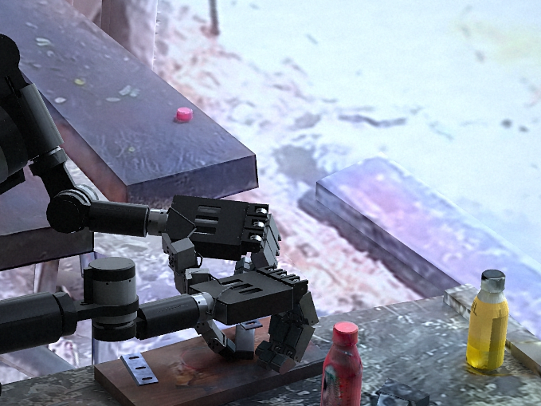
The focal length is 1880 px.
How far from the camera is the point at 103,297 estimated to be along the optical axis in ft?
8.55

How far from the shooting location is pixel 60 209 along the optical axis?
293.3cm

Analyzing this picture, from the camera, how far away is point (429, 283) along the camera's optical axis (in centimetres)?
472.0

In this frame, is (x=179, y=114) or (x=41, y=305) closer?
(x=41, y=305)

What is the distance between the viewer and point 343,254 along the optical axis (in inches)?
190.65

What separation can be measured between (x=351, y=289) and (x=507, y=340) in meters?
1.72

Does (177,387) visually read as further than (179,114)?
No

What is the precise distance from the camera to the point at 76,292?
15.097 ft

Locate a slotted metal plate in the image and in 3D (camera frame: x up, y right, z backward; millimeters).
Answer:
(147, 373), at (-256, -184, -2818)

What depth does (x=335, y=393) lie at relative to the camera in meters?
2.71

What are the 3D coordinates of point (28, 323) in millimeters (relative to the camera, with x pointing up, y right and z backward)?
(-162, -326, -2529)

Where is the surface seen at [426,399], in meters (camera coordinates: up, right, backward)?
(-0.293, 0.234, -2.813)

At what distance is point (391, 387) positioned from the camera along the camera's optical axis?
2.84m

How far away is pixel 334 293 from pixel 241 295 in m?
1.93

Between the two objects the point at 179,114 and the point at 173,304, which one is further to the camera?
the point at 179,114

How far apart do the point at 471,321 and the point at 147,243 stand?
205.3 centimetres

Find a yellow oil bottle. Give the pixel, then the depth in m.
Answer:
(481, 359), 2.901 m

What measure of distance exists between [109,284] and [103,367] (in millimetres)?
274

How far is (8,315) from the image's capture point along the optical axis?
2.52 meters
